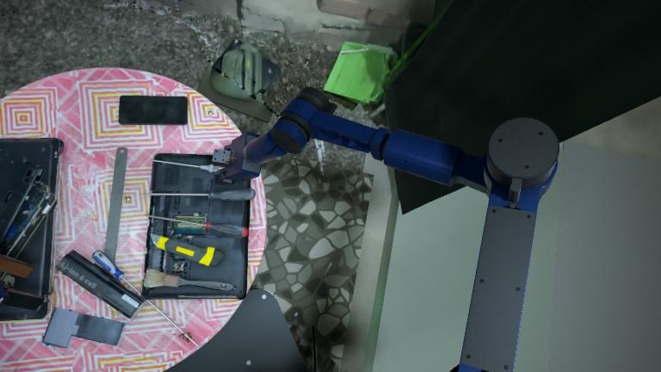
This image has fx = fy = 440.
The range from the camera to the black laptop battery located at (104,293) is ninety-six centimetres.
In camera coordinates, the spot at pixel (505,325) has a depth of forty-seven centimetres.
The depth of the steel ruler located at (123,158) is one hundred five centimetres.
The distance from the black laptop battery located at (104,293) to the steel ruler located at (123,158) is thirty-one centimetres.
